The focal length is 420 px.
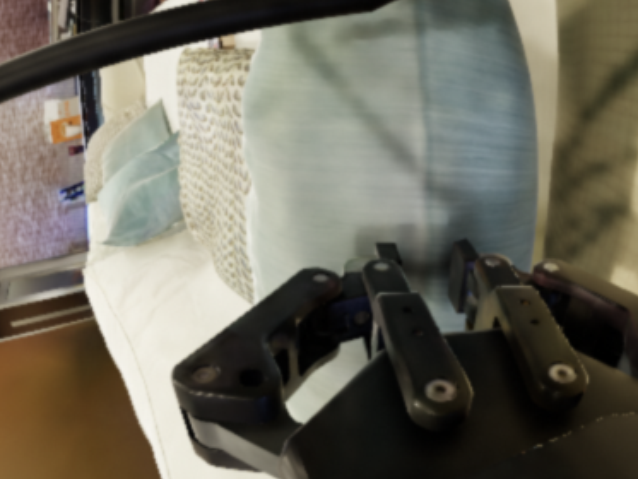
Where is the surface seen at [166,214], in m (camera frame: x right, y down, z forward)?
(-0.362, -0.054, 0.945)

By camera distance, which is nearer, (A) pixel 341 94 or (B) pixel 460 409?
(B) pixel 460 409

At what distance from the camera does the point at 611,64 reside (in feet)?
0.474

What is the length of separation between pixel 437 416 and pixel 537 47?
37.8cm

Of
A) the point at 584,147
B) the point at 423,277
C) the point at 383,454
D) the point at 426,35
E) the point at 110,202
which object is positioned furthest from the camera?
the point at 110,202

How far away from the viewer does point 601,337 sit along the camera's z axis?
0.105 meters

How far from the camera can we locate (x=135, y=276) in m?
0.906

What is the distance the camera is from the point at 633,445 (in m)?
0.032

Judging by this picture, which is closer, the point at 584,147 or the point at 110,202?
the point at 584,147

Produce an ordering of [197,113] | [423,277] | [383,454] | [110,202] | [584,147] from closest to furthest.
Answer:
[383,454]
[423,277]
[584,147]
[197,113]
[110,202]

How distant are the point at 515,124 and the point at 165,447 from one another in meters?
0.599

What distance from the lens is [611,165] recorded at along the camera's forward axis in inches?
6.01

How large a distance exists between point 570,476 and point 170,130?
4.836ft

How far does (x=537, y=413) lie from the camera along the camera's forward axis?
0.225 feet

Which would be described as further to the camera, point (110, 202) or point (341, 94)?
point (110, 202)

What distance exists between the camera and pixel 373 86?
0.123 metres

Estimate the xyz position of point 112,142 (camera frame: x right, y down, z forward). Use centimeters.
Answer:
(-77.6, -34.6, 139.5)

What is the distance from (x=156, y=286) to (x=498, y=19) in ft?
2.859

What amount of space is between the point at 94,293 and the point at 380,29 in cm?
101.2

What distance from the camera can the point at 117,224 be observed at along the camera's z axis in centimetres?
95.2

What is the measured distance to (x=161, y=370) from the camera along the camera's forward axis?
0.647 metres

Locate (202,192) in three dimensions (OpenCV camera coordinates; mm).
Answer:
(-217, -85, 752)

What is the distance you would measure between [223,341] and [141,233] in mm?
932
